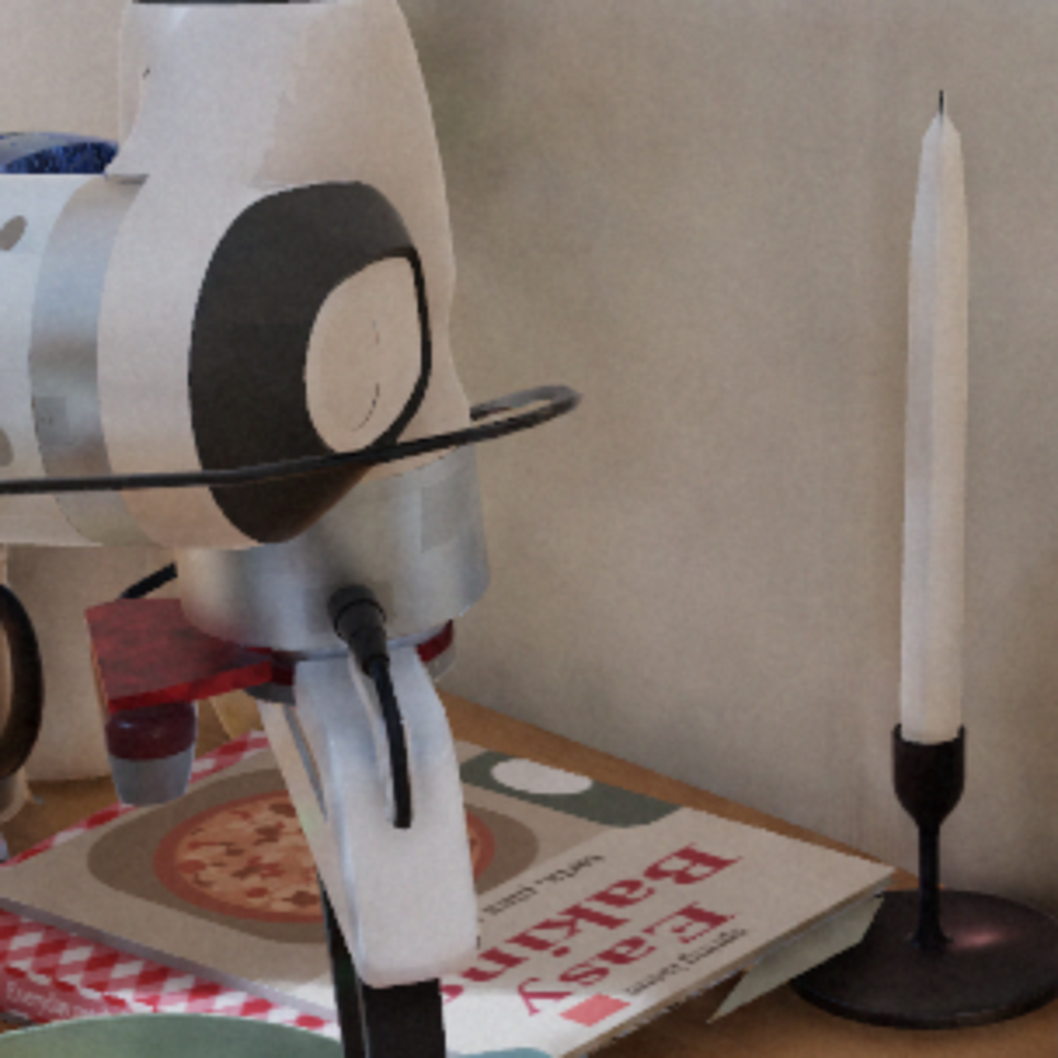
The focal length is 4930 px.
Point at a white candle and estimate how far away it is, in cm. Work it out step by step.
Position in the image: (937, 673)
Endpoints: (930, 744), (941, 90)
Apparent size = sqrt((941 - 930)^2 + (744 - 90)^2) = 654 px
True size ≈ 24.0 cm
Depth = focal length * true size / apparent size = 4930 * 24.0 / 654 = 180.9 cm
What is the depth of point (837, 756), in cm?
195.3
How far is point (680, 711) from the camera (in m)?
2.012
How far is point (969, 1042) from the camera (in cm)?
180.6
